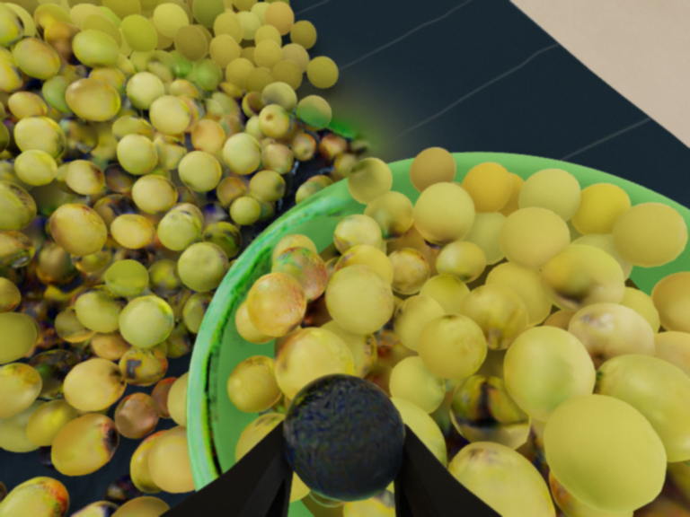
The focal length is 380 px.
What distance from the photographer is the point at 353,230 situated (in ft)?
0.744

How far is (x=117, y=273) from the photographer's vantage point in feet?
0.835

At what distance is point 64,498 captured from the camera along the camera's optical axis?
0.236 meters

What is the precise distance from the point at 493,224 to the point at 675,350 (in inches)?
4.10

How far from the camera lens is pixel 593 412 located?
117 millimetres

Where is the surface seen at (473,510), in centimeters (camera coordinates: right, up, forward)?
(2.1, -4.0, 6.2)

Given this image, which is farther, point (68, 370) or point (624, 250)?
point (68, 370)

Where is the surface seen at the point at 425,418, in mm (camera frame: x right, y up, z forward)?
(31, -62, 149)

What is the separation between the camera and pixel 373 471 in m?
0.082

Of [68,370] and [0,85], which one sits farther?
[0,85]

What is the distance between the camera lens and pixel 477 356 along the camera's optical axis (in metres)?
0.156

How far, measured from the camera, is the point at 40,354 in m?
0.283

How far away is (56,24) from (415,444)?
0.428 m

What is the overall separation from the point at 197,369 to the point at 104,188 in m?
0.218

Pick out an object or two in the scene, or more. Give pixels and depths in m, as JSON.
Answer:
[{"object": "fruit", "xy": [351, 451], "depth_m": 0.081}]

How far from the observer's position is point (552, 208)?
0.692 feet

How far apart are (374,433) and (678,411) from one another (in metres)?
0.110
